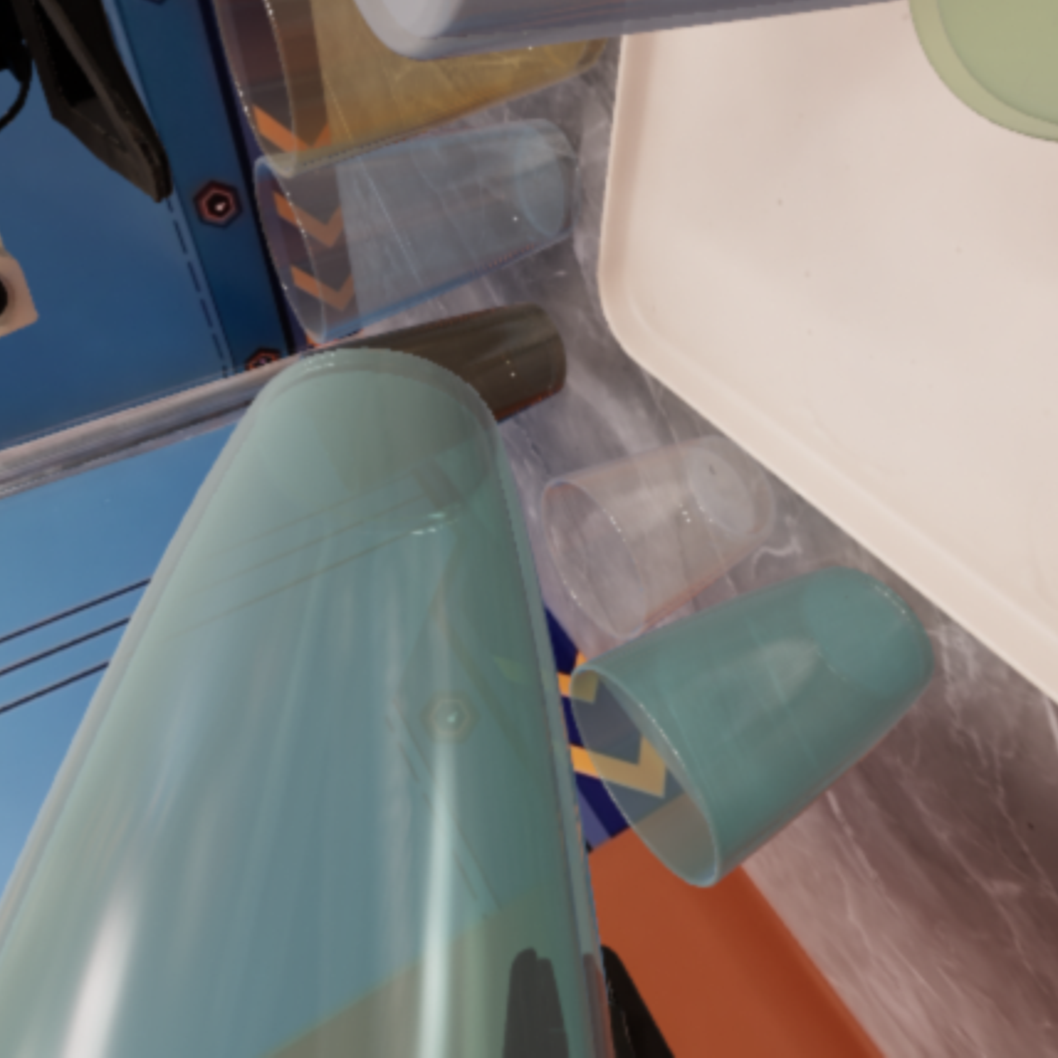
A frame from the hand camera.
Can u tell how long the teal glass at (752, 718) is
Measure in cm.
13.1 centimetres
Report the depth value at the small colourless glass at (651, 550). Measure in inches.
10.7 inches
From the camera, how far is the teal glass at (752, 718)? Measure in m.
0.225 metres
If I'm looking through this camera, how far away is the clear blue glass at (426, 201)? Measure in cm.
30.6 centimetres
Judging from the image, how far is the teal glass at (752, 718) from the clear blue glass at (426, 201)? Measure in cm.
23.3 centimetres
